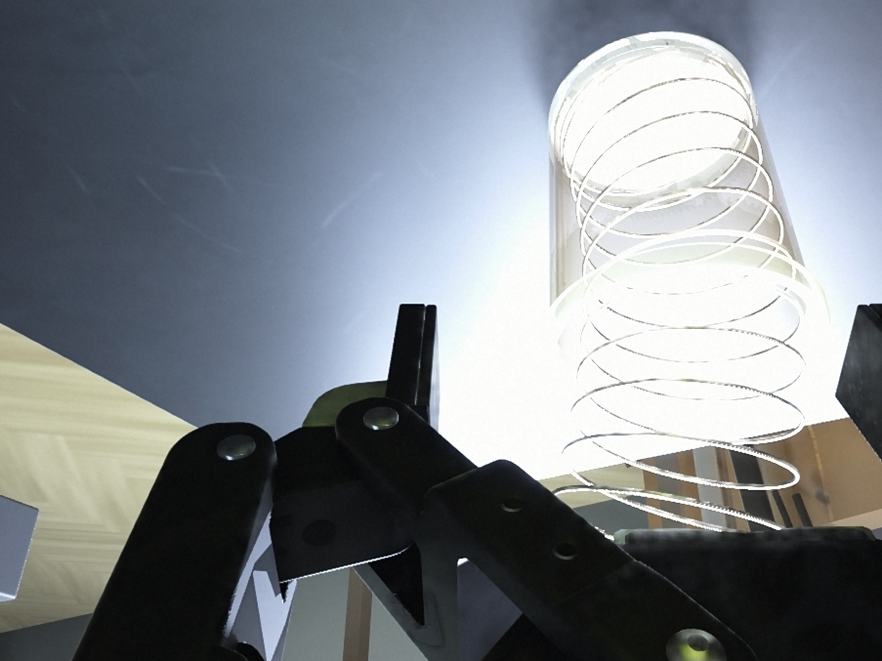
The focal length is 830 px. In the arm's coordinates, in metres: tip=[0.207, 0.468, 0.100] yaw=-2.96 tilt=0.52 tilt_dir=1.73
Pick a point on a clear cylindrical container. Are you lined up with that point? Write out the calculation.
Clear cylindrical container: pixel (662, 148)
Going straight down, the gripper lands at: (610, 124)
Offset right in the picture ≈ 0.005 m
Offset up in the picture ≈ 0.025 m, ignoring height (the point only appears below the landing spot because of the viewpoint)
Picture right, in the arm's axes = (cos(yaw), sin(yaw)) = (cos(-2.96), sin(-2.96)) = (-0.984, -0.181)
Picture up, in the arm's axes = (-sin(yaw), cos(yaw)) = (0.181, -0.984)
Move = offset right · picture right + offset up · picture up = 0.005 · (-0.984, -0.181) + 0.025 · (0.181, -0.984) = (0.000, -0.026) m
Target = tip + move = (0.207, 0.468) + (0.000, -0.026) = (0.207, 0.442) m
Length of the move = √(0.000² + (-0.026)²) = 0.026 m
Lined up (within 0.02 m)? 0.026 ≥ 0.02, so no
